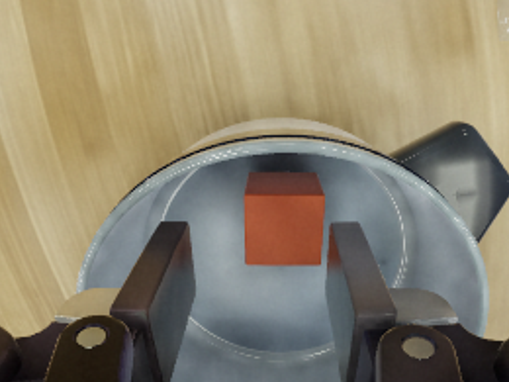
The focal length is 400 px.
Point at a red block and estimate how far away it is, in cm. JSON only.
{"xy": [294, 206], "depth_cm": 12.5}
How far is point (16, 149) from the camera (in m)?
0.15
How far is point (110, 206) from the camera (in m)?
0.16
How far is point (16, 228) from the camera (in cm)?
16.0
